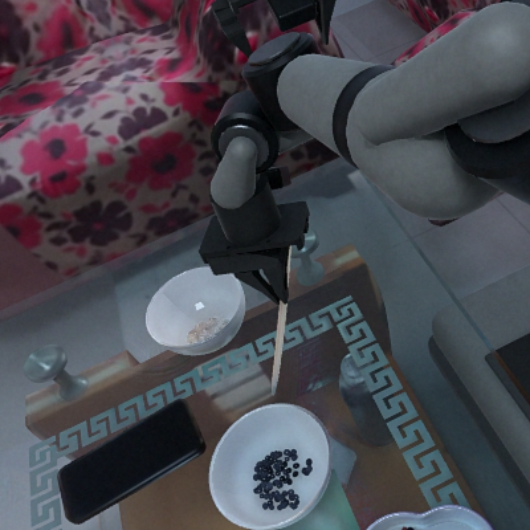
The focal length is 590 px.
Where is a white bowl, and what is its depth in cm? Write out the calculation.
Location: (244, 506)
Endpoints: (209, 466), (331, 466)
Span in pixels = 331 - 209 = 122 px
Real span: about 12.1 cm
Distance from the camera = focal length * real span / span in pixels = 590 * 12.1 / 122 = 58.5 cm
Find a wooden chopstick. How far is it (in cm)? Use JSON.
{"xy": [280, 318], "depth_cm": 61.9}
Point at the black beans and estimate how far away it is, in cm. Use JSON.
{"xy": [277, 463], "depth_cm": 58.8}
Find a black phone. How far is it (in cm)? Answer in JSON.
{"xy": [175, 423], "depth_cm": 65.6}
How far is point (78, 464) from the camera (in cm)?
64.7
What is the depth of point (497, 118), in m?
0.222
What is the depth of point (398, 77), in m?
0.251
